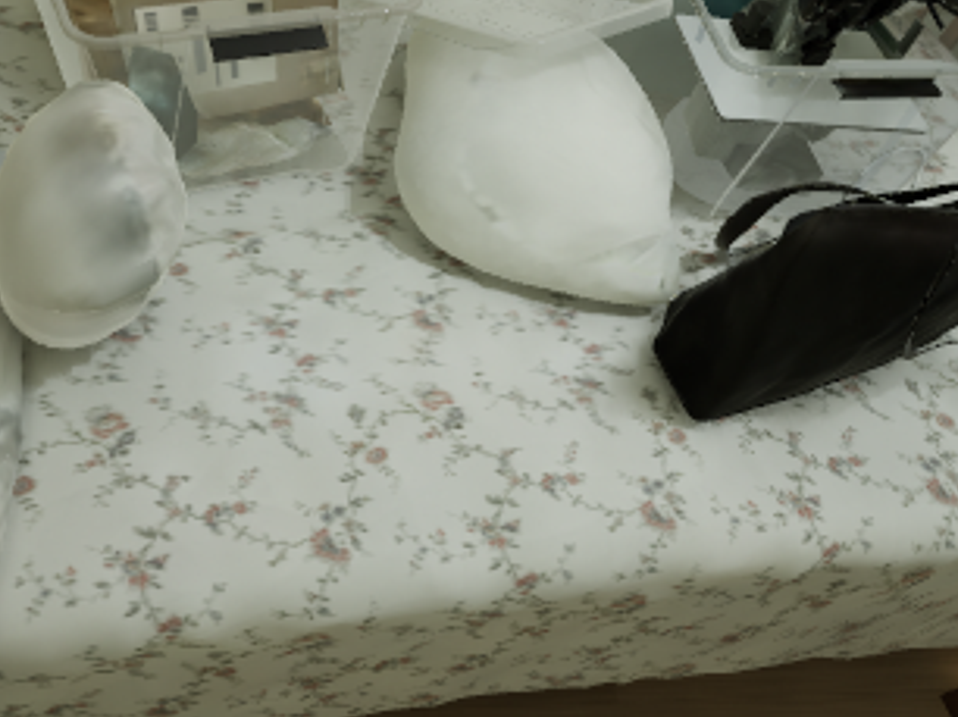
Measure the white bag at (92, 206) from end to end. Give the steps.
True size ≈ 20.2 cm
Endpoints: (0, 300), (165, 134)
Apparent size = √((165 - 0)² + (300 - 134)²) = 234 px
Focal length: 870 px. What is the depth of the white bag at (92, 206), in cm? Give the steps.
Depth = focal length · true size / apparent size = 870 · 20.2 / 234 = 75.1 cm
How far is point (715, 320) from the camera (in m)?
0.93
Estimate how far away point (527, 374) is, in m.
0.96
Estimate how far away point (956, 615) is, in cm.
113.7
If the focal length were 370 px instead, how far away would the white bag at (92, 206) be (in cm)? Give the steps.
Depth = focal length · true size / apparent size = 370 · 20.2 / 234 = 31.9 cm
